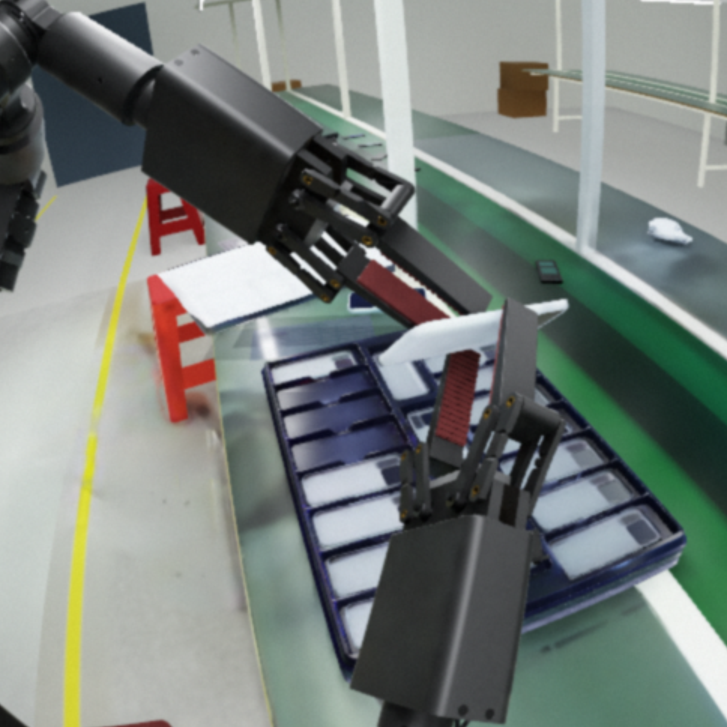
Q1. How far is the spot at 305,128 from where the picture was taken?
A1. 11.7 in

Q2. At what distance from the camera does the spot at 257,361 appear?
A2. 40.1 in

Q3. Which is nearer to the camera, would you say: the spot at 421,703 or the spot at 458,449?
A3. the spot at 421,703

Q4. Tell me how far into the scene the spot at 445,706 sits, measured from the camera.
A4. 8.2 in

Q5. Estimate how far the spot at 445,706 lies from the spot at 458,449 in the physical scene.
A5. 6.7 in

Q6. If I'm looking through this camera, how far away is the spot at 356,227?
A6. 12.2 in

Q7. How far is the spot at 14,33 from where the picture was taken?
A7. 11.1 in

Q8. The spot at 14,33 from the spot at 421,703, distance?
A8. 17.5 in

